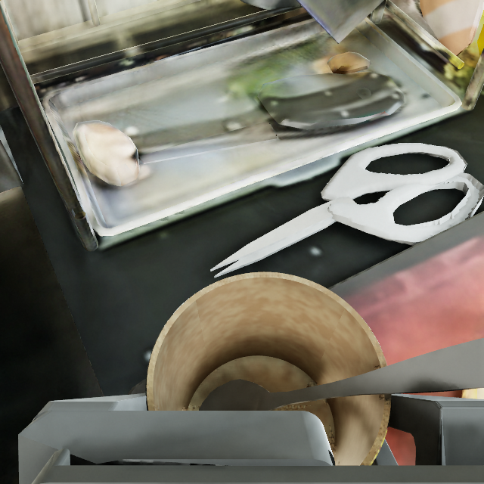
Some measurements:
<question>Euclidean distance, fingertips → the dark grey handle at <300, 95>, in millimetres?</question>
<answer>276 mm.</answer>
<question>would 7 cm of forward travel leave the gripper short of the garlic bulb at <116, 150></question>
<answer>Yes.</answer>
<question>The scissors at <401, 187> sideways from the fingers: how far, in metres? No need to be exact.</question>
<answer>0.10 m right.</answer>
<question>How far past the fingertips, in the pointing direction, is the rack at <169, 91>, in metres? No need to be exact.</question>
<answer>0.24 m.</answer>
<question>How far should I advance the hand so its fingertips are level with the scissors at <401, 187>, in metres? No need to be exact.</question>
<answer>0.15 m.</answer>
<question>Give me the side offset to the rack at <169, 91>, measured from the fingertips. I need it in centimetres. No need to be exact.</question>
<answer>7 cm left.</answer>
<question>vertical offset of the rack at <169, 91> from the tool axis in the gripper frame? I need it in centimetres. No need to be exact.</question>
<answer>16 cm up.</answer>
